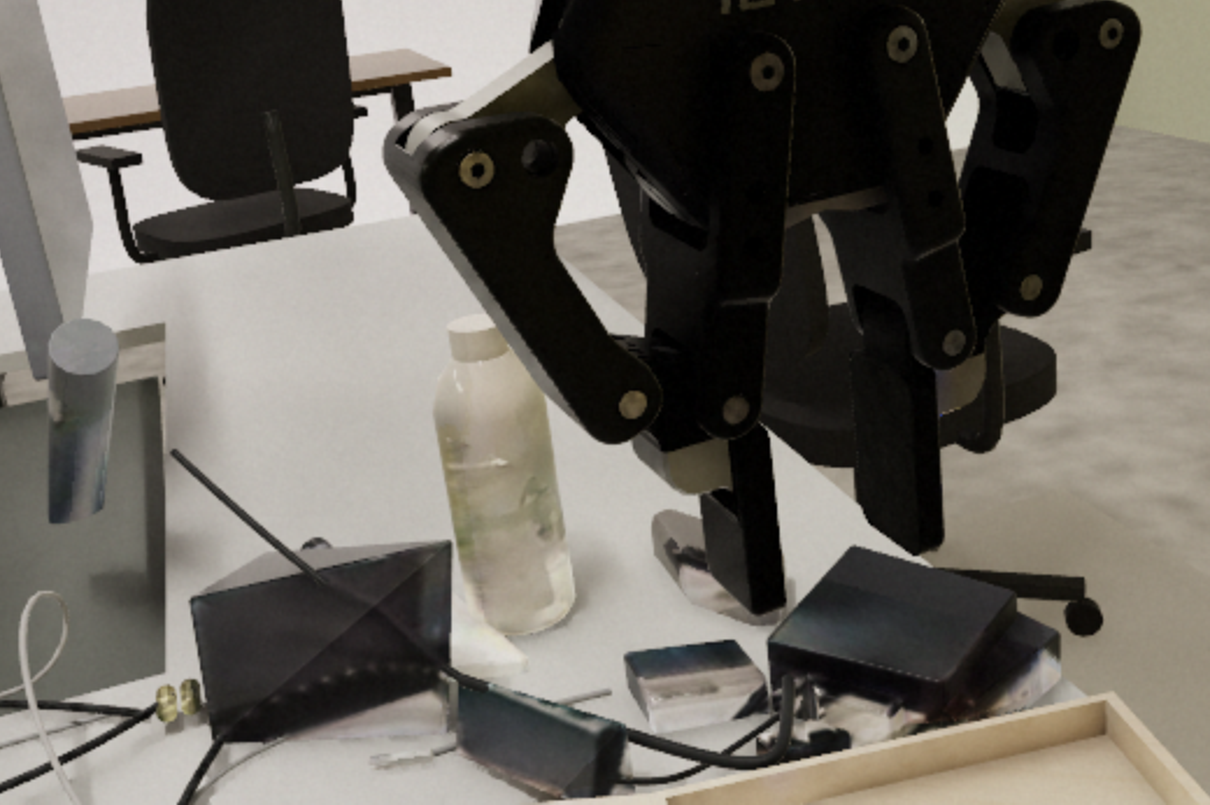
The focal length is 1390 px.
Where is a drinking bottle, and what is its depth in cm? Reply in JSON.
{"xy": [527, 596], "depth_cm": 89.0}
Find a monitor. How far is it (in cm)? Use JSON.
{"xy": [5, 75], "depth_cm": 101.1}
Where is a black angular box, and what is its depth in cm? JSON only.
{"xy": [254, 659], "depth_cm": 82.6}
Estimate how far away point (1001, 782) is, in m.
0.684
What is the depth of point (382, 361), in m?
1.470
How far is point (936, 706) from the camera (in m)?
0.726
